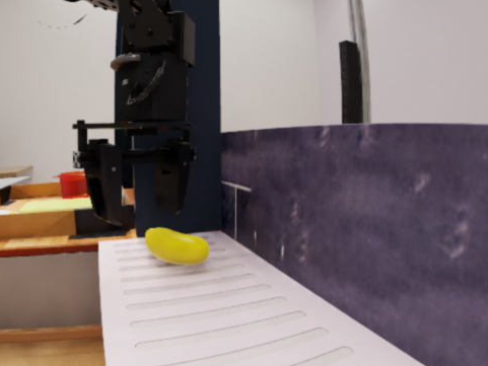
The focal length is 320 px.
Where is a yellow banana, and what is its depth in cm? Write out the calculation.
Position in the image: (171, 252)
Edges: (171, 263), (179, 233)
Span in pixels = √((179 − 171)² + (263 − 233)²) = 31 px
Physical span ≈ 2.2 cm
Distance = focal length × physical span / span in pixels = 320 × 2.2 / 31 = 22.7 cm
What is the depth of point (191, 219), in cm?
31.0
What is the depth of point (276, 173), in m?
0.21
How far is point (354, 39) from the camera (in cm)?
33.9
